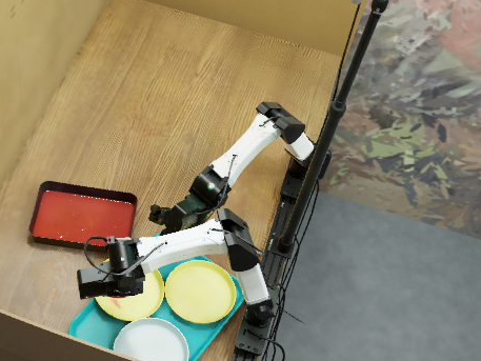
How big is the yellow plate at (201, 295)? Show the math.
True size: about 18.2 cm
Edges: (165, 292), (235, 292)
Size in pixels = 235 - 165 = 70 px
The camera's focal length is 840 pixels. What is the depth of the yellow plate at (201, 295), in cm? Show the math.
Distance from the camera = focal length * true size / size in pixels = 840 * 18.2 / 70 = 218.4 cm
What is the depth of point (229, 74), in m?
2.678
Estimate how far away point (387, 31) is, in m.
2.677
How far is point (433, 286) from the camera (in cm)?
314.2
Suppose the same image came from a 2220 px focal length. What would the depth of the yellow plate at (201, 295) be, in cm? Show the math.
Distance from the camera = focal length * true size / size in pixels = 2220 * 18.2 / 70 = 577.2 cm
